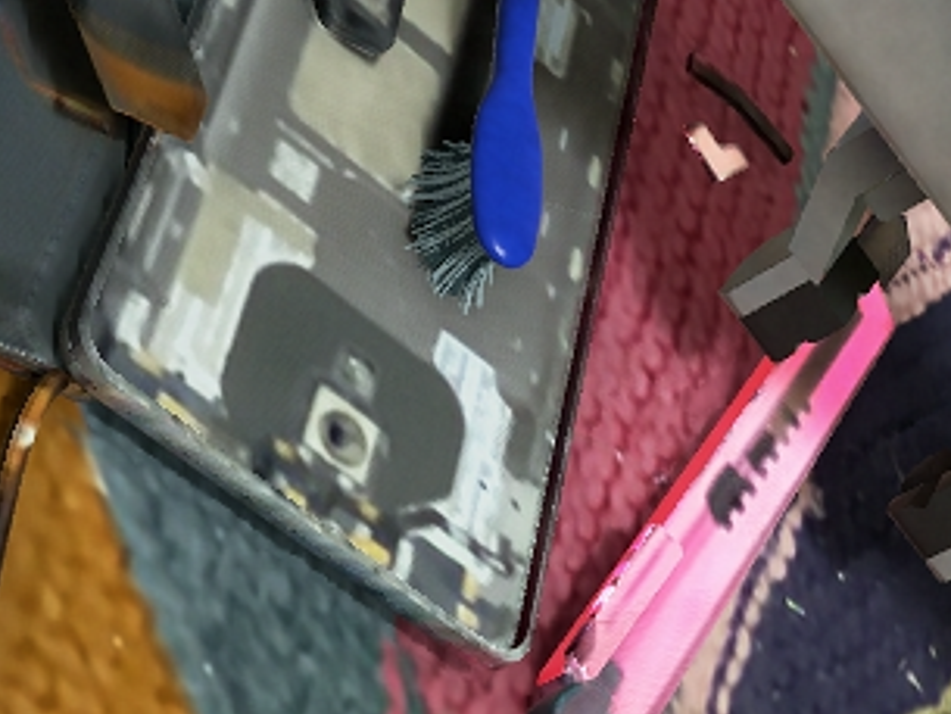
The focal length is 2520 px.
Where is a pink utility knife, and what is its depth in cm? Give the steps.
Location: (784, 441)
Edge pixels: (702, 443), (791, 498)
Size in the image = √((791 − 702)² + (498 − 443)²) = 105 px
Real size ≈ 1.8 cm
Distance from the camera = focal length × real size ÷ size in the image = 2520 × 1.8 ÷ 105 = 43.2 cm
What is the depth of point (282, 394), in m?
0.34
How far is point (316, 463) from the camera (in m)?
0.34
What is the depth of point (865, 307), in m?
0.45
